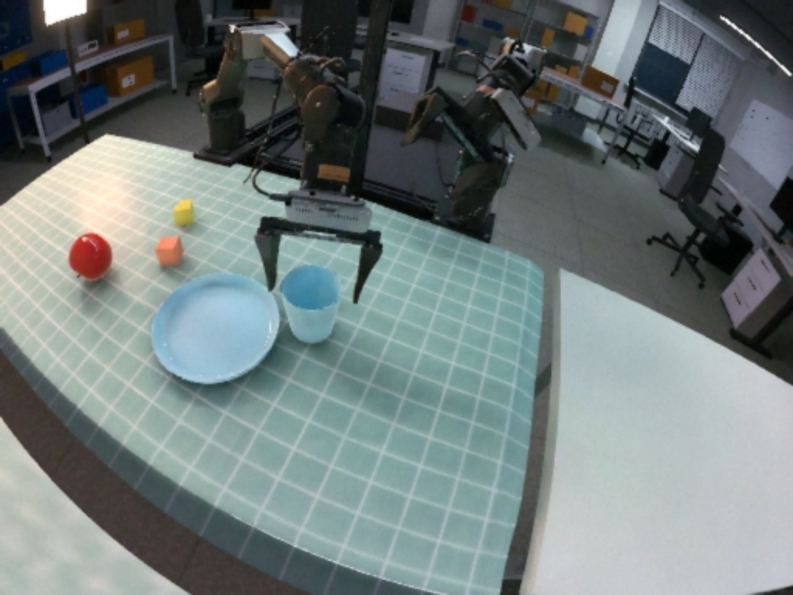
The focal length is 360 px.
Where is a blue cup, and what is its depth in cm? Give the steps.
Location: (305, 288)
Edges: (311, 265), (311, 342)
Size in pixels = 342 − 265 = 77 px
Physical size ≈ 9.9 cm
Distance = focal length × physical size / size in pixels = 360 × 9.9 / 77 = 46.3 cm
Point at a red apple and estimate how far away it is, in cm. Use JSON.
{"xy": [89, 256], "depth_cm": 41.4}
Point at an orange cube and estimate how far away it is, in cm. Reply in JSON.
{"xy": [172, 254], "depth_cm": 49.9}
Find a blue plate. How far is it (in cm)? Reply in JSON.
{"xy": [189, 344], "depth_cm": 42.3}
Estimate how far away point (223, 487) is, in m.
0.321
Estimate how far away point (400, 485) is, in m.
0.364
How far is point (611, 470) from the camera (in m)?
0.408
